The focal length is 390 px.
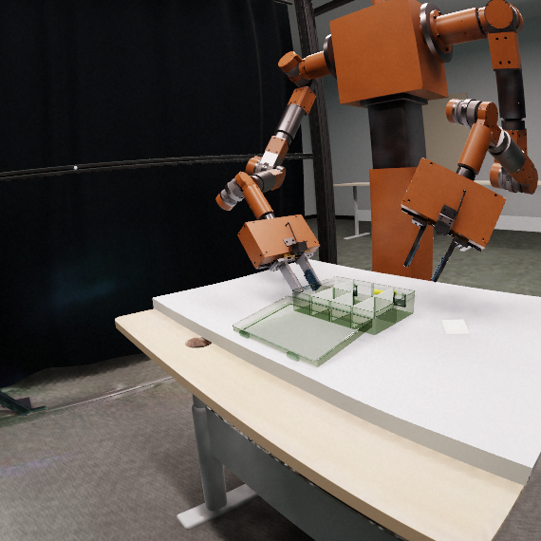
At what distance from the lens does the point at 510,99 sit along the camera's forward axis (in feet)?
2.335

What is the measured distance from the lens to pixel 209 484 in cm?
92.0

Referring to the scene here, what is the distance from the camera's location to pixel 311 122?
2157 millimetres

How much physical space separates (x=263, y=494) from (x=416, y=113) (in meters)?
1.004

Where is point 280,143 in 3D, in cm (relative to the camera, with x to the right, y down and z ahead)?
(3.6, -39.2, 117.7)

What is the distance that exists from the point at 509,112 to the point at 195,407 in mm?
984

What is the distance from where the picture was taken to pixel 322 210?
7.367ft

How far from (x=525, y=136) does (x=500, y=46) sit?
0.212 meters

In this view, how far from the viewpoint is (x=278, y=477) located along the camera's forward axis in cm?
68.3

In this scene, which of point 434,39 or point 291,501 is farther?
point 434,39

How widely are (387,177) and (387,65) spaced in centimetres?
29.7

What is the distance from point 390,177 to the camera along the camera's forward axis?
3.259 ft

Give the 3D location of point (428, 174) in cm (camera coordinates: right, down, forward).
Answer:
(26.1, -15.0, 59.5)

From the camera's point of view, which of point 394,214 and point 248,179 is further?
point 394,214

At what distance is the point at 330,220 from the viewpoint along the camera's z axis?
7.404 feet

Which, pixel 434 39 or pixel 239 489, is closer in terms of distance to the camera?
pixel 434 39

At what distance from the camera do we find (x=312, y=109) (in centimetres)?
212.1
